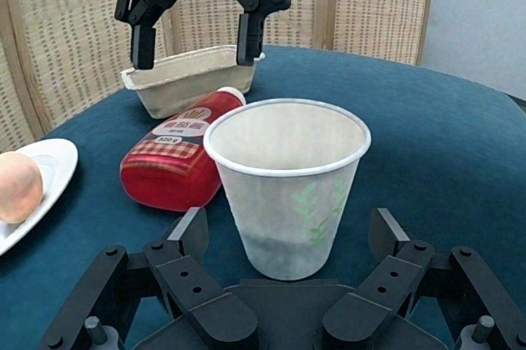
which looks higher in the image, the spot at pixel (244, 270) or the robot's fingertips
The robot's fingertips.
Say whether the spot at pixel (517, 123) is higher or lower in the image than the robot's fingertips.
Higher.
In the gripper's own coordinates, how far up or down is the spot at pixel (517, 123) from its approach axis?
45 mm up.
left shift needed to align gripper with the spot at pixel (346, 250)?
No.
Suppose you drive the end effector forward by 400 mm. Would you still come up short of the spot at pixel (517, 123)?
No.
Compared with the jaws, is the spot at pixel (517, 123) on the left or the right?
right
